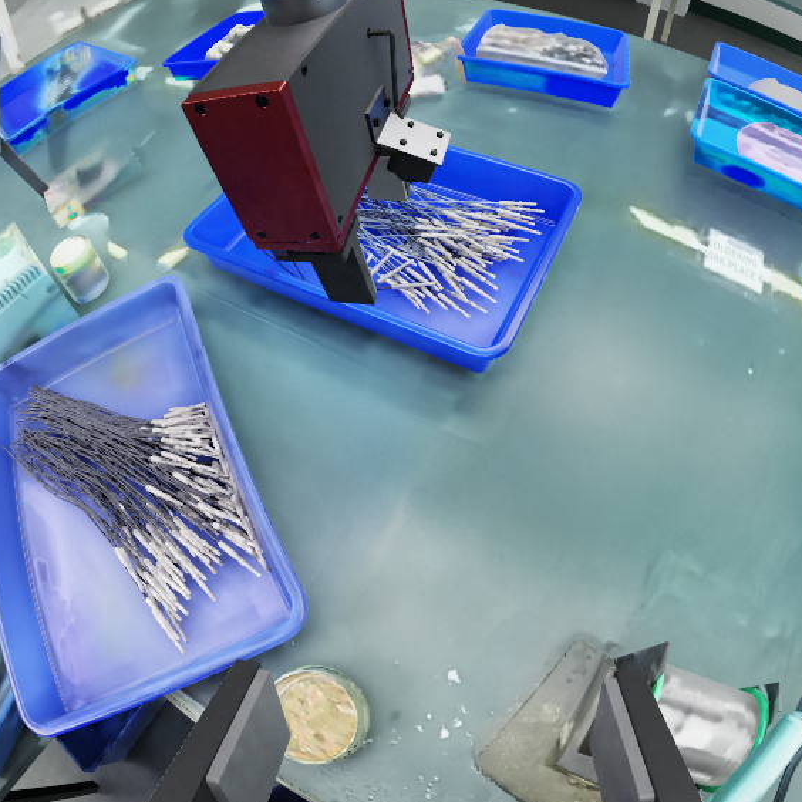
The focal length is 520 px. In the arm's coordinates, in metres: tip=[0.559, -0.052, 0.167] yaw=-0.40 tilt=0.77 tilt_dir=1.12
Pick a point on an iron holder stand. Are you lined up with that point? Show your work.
Iron holder stand: pixel (563, 684)
Going straight down, the gripper lands at: (440, 686)
Offset right in the image ≈ 0.086 m
Offset up in the image ≈ -0.001 m
Image right, in the arm's axes = (cos(yaw), sin(yaw)) = (cos(-0.40), sin(-0.40)) = (0.921, -0.389)
Image up, in the arm's axes = (-sin(yaw), cos(yaw)) = (0.389, 0.921)
Move = offset right * image right + offset up * image up = 0.086 * (0.921, -0.389) + (-0.001) * (0.389, 0.921) = (0.079, -0.034) m
New position = tip + move = (0.559, -0.052) + (0.079, -0.034) = (0.638, -0.086) m
Length of the move = sqrt(0.079^2 + (-0.034)^2) = 0.086 m
Lined up (within 0.02 m)? 0.086 >= 0.02, so no
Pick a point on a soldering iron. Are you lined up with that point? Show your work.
Soldering iron: pixel (761, 772)
Going straight down, the gripper lands at: (440, 686)
Offset right in the image ≈ 0.137 m
Offset up in the image ≈ -0.052 m
Image right, in the arm's axes = (cos(yaw), sin(yaw)) = (cos(-0.40), sin(-0.40)) = (0.921, -0.389)
Image up, in the arm's axes = (-sin(yaw), cos(yaw)) = (0.389, 0.921)
Move = offset right * image right + offset up * image up = 0.137 * (0.921, -0.389) + (-0.052) * (0.389, 0.921) = (0.106, -0.101) m
New position = tip + move = (0.559, -0.052) + (0.106, -0.101) = (0.665, -0.153) m
Length of the move = sqrt(0.106^2 + (-0.101)^2) = 0.146 m
Lined up (within 0.02 m)? 0.146 >= 0.02, so no
